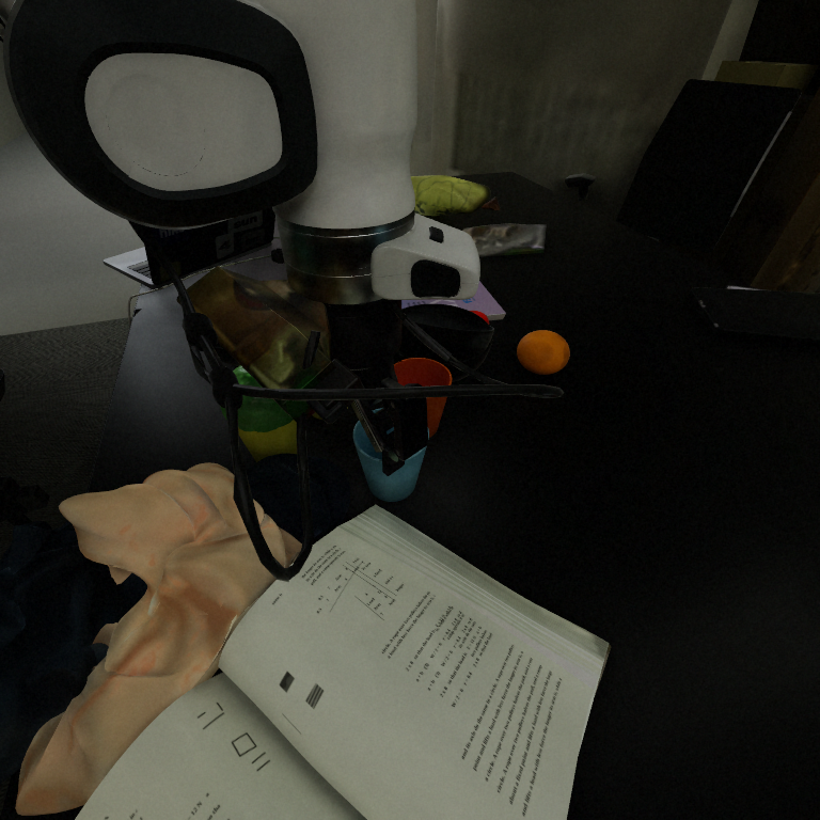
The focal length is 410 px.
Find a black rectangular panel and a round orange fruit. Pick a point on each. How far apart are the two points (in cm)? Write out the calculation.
Black rectangular panel: at (699, 162), depth ≈ 147.5 cm
Round orange fruit: at (537, 344), depth ≈ 59.4 cm
Difference in the image plane ≈ 117.7 cm
Depth difference = 147.5 − 59.4 = 88.1 cm
Straight-line distance = √(difference in the image plane² + depth difference²) = √(117.7² + 88.1²) = 147.0 cm
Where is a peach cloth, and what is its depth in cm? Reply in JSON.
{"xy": [145, 668], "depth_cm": 28.6}
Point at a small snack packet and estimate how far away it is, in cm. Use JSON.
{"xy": [511, 234], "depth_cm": 98.7}
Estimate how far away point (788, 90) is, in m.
1.28
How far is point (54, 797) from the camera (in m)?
0.25
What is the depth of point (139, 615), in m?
0.30
